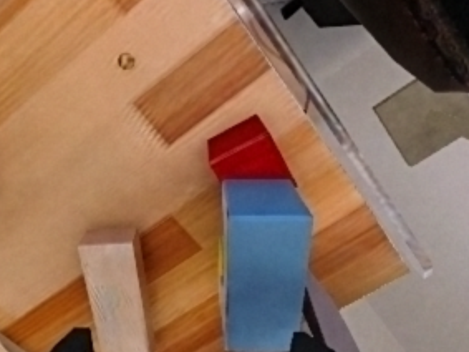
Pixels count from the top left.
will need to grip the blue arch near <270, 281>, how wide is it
Around 30 millimeters across.

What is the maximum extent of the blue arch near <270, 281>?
I'd put the blue arch near <270, 281> at 66 millimeters.

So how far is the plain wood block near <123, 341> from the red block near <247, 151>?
Approximately 140 millimeters.

